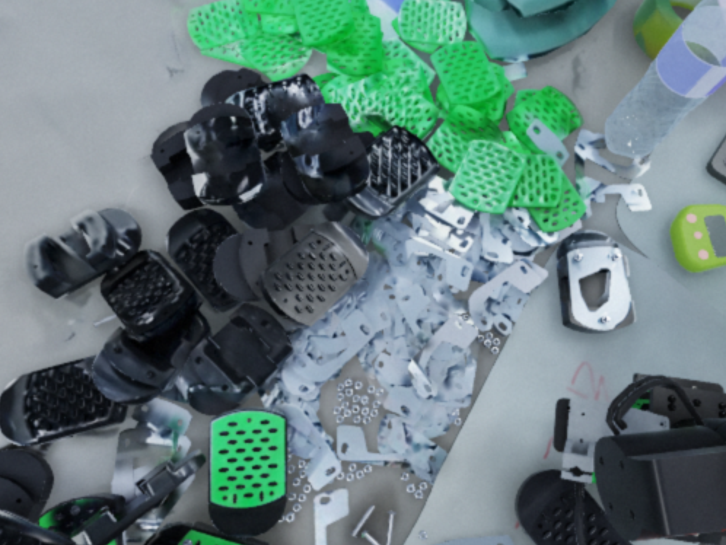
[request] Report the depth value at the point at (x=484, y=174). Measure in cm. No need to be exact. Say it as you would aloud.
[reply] Fifty-two centimetres
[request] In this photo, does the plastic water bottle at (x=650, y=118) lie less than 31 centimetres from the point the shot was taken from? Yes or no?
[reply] No
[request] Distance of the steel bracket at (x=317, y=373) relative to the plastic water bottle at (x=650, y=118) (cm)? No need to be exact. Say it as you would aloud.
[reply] Forty-one centimetres
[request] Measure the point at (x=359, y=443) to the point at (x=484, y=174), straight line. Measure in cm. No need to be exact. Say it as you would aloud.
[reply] Thirty centimetres
